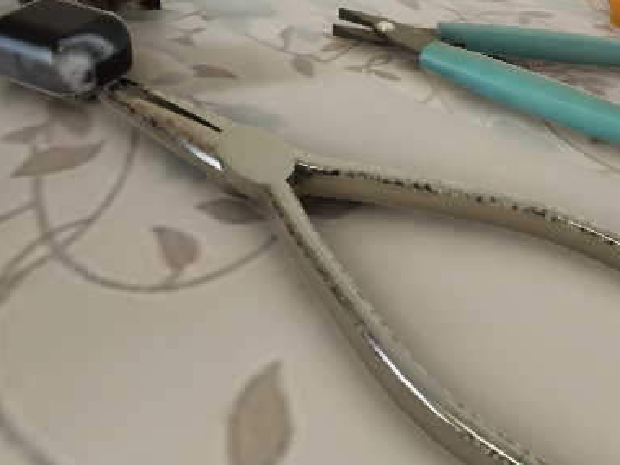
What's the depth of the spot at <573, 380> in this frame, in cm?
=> About 9.9 centimetres.
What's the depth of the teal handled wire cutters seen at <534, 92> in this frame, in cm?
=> About 15.8 centimetres.
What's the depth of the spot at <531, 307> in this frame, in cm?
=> About 11.1 centimetres.
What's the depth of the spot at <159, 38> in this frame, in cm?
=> About 19.0 centimetres.
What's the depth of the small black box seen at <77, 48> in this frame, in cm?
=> About 14.8 centimetres.
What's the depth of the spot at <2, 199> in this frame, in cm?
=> About 13.0 centimetres.
